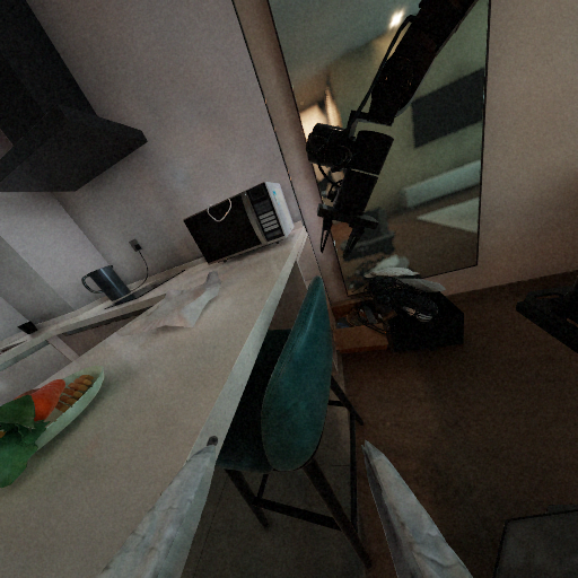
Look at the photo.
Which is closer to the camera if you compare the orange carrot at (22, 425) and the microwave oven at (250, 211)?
It's the orange carrot.

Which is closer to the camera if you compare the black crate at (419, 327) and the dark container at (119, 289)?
It's the black crate.

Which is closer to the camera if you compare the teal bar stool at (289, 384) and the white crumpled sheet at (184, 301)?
It's the teal bar stool.

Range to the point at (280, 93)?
That's 99.0 cm.

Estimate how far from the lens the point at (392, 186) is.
Estimated at 109.1 cm.

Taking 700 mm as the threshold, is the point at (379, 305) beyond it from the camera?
Yes.

